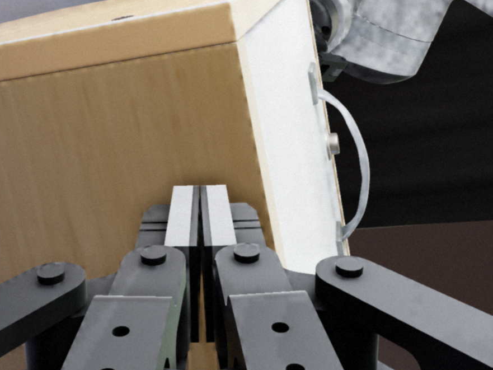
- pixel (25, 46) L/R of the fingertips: left
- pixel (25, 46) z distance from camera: 0.177 meters
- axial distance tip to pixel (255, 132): 0.022 meters
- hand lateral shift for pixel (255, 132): right: 0.016 meters
